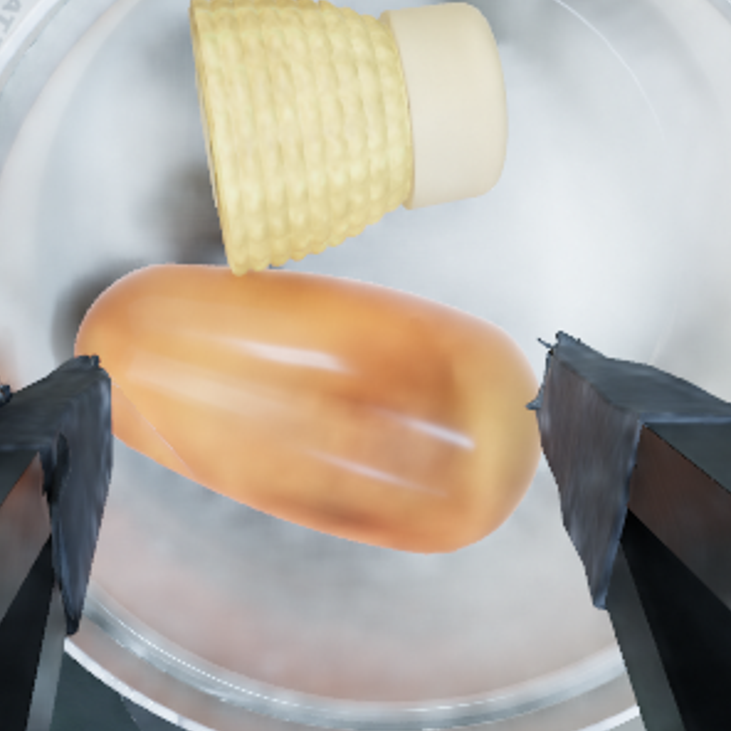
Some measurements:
How far back from the lens is the orange toy carrot located at 388,448? Tell me briefly. Answer: Somewhere near 171 mm.
How far back from the lens is pixel 16,547? Tell me briefly. Answer: Somewhere near 107 mm.
How far back from the lens is pixel 670,324? Tell me briefly. Answer: Somewhere near 208 mm.
